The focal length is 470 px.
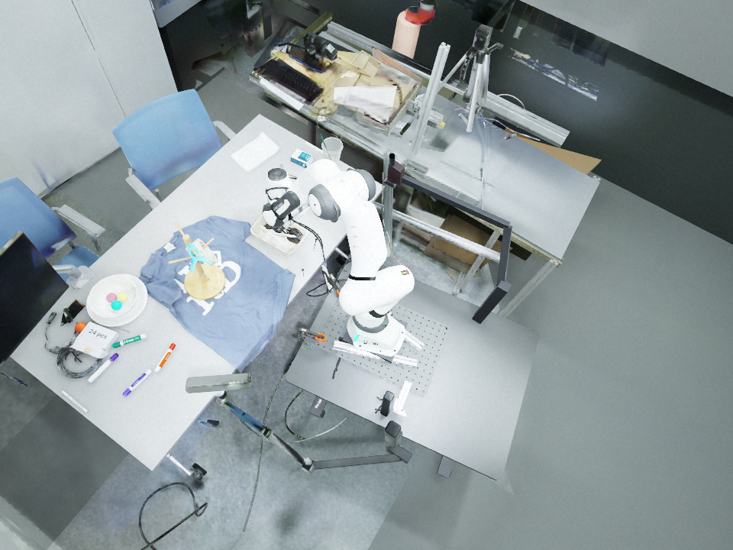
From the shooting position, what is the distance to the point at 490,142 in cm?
249.7

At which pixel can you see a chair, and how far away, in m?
(153, 145), 2.256 m

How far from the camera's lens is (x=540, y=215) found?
2.319 metres

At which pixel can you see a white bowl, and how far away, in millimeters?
(100,303), 1807 millimeters

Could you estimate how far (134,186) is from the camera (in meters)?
2.183

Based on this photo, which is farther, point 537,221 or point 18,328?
point 537,221

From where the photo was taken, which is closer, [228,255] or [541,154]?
[228,255]

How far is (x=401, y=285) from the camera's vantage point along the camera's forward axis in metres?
1.489

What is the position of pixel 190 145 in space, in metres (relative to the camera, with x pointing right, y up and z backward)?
(-0.900, 0.661, -2.378)

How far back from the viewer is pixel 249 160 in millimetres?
2242

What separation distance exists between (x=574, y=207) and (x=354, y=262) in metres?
1.454

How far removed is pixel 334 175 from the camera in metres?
1.439

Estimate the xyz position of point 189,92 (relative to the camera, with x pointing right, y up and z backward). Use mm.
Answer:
(-847, 872, -2230)

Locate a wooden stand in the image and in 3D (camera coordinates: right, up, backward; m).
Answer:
(203, 279), at (-0.659, -0.020, -1.883)

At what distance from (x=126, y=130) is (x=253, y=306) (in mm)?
1039

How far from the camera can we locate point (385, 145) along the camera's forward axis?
2389mm

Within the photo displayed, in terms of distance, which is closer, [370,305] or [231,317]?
[370,305]

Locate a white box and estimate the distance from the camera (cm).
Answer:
(97,342), 173.1 cm

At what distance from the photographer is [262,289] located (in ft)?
6.367

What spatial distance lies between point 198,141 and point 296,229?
81.0 centimetres

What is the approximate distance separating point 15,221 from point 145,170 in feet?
1.942

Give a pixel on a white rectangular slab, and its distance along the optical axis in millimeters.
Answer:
(247, 154), 2257 millimeters
